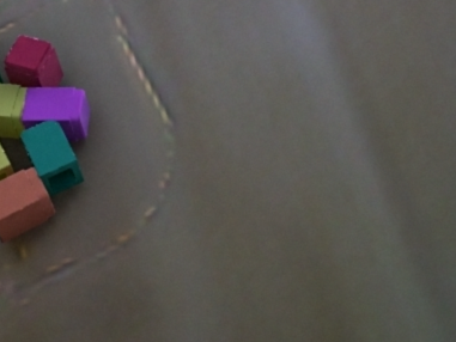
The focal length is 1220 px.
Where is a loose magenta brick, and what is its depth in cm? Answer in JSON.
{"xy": [36, 113], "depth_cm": 23.4}
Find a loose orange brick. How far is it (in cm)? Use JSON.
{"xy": [30, 196], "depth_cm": 22.3}
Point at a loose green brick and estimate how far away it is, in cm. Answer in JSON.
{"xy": [49, 144], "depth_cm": 22.9}
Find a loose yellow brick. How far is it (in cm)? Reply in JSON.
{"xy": [4, 114], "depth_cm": 23.5}
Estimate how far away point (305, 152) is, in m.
0.228
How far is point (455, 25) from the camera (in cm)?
24.0
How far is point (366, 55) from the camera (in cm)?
23.9
